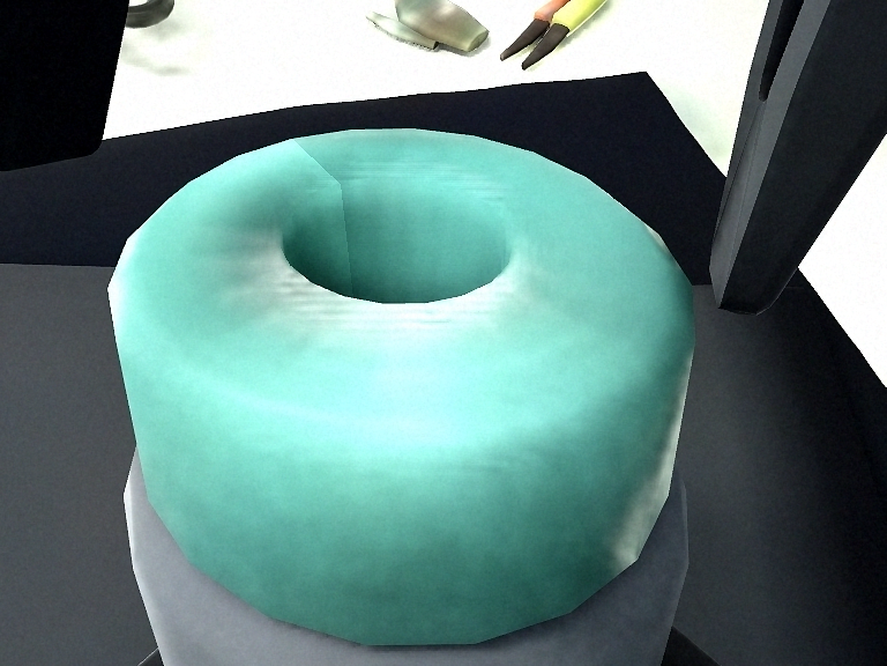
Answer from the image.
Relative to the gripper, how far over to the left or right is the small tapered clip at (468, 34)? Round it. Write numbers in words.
Right: three centimetres.
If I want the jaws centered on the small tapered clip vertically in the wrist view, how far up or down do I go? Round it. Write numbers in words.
Up: six centimetres.
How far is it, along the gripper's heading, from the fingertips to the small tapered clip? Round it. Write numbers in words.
Thirty-six centimetres.
